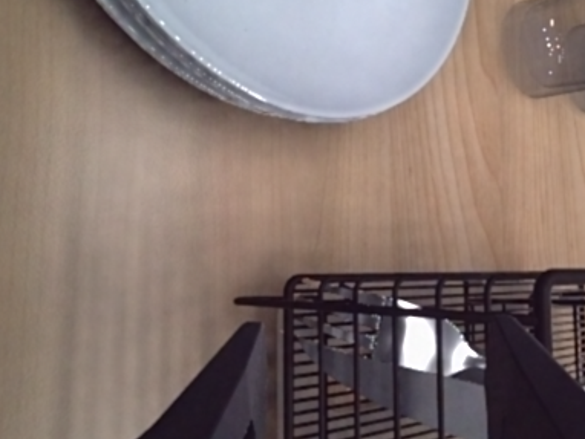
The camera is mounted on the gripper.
- In this picture, how far from the camera is the point at (52, 421)? Measure in centimeters.
- approx. 23.3 cm
- How far away does the point at (5, 72) sit from the point where this was shot? Measure in centimeters.
- approx. 22.9 cm
- Next: the point at (330, 83) or the point at (495, 181), which is closer to the camera?
- the point at (330, 83)
- Where along the depth axis is the point at (111, 227), counting from the camera? Measure in centimeters.
- approx. 24.8 cm
- For the log: distance between the point at (274, 410) and the point at (111, 227)? Measure in centimeters.
- approx. 9.5 cm
- camera distance: the point at (241, 430) less than the point at (274, 410)? Answer yes or no.
- yes
- Please give distance of the point at (330, 83) from the point at (495, 181). Measure in centimeters.
- approx. 14.3 cm
- What's the straight distance from the point at (52, 421) over to the point at (5, 72)? Measure in centimeters.
- approx. 10.6 cm
